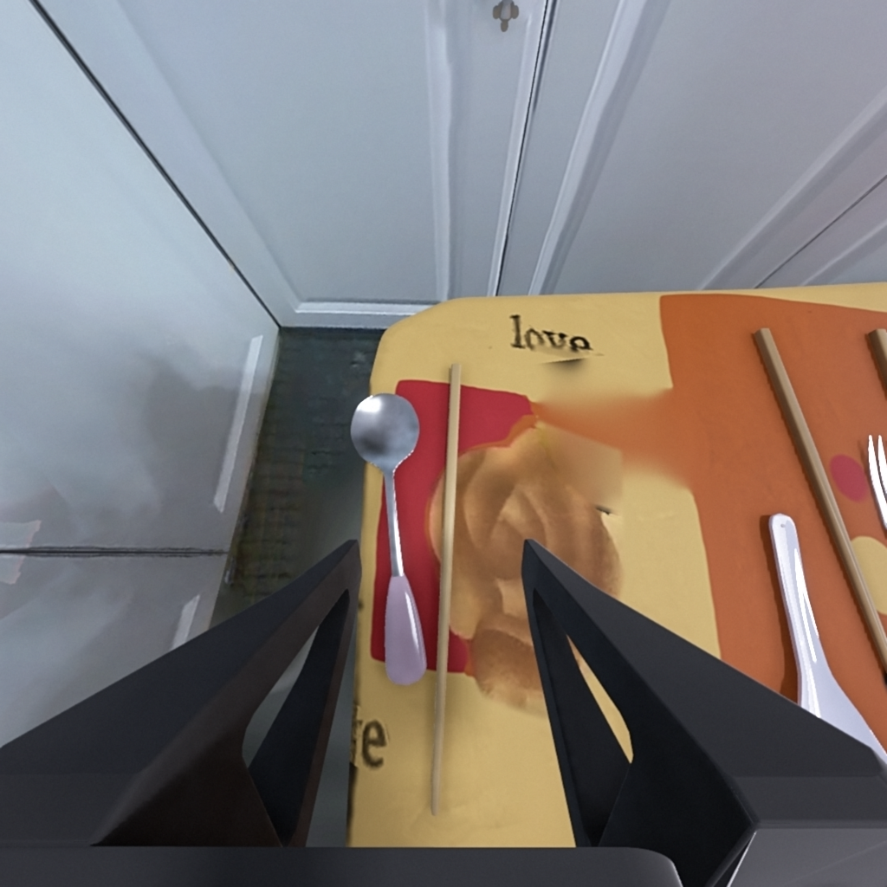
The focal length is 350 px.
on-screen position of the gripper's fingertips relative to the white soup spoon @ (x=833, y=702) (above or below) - above
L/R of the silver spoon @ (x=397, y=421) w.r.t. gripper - left
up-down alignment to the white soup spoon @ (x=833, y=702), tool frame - down by 104 mm
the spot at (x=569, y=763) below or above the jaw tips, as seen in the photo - below
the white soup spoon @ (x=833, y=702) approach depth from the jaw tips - 16 mm
